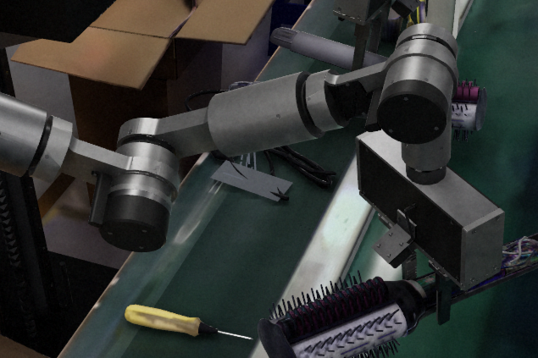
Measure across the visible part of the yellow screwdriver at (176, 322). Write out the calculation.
Physical span ~ 14.7 cm
Endpoints: (125, 312), (251, 337)
Span in the image = sqrt((251 - 125)**2 + (337 - 312)**2) = 128 px
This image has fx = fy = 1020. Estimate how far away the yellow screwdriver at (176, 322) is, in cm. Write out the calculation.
Depth = focal length * physical span / span in the image = 1020 * 14.7 / 128 = 117.1 cm
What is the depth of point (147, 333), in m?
1.159
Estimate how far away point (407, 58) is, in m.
0.811
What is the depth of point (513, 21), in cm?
167.4
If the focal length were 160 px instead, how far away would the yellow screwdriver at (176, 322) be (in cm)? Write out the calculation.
Depth = focal length * physical span / span in the image = 160 * 14.7 / 128 = 18.4 cm
